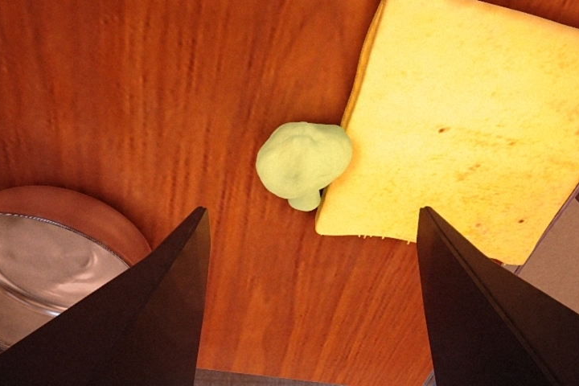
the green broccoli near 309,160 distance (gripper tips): 4 cm
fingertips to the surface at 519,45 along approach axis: 5 cm
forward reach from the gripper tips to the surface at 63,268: 8 cm
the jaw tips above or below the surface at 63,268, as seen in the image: above
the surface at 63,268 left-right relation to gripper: left
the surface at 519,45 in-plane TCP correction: right 7 cm; up 4 cm
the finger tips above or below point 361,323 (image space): above
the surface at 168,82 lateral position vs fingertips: left 5 cm
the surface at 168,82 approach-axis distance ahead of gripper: 6 cm
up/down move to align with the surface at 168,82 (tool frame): up 3 cm
